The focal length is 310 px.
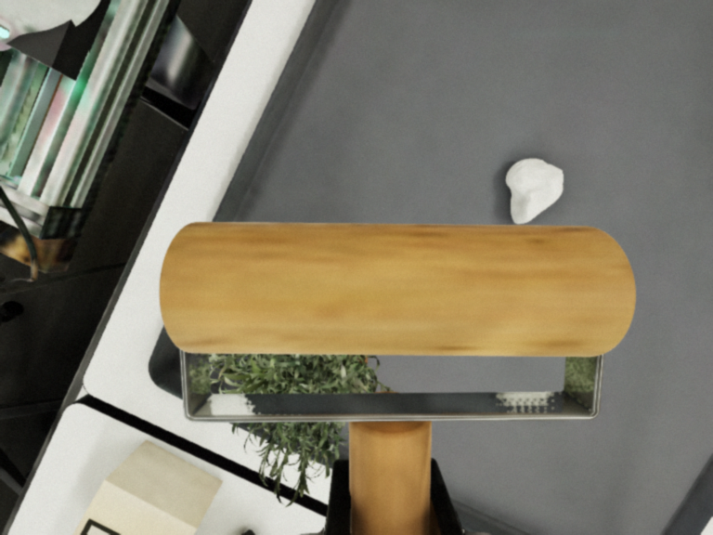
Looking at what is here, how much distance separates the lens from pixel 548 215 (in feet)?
1.05

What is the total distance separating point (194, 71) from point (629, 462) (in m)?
0.78

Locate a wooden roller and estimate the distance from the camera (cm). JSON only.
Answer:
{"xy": [297, 264], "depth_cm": 7.6}

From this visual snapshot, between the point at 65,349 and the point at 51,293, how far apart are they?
205 mm

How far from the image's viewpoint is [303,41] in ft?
0.94

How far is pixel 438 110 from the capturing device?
309 millimetres

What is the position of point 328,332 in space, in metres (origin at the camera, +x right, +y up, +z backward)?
(-0.007, -0.016, -0.078)

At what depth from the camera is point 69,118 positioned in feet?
1.07

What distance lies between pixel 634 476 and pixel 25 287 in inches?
40.19

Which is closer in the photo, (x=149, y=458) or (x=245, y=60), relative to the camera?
(x=245, y=60)

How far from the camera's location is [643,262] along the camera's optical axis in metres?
0.33

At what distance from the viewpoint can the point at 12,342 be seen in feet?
3.62

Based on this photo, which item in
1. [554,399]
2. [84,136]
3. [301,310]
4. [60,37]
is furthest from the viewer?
[84,136]

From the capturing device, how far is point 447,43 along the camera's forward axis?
0.996 ft

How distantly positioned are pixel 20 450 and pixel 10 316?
52.4cm

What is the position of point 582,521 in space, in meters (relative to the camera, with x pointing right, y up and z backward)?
(0.261, -0.293, -0.356)

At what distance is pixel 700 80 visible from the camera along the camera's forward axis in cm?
31.0

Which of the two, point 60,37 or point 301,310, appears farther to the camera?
point 60,37
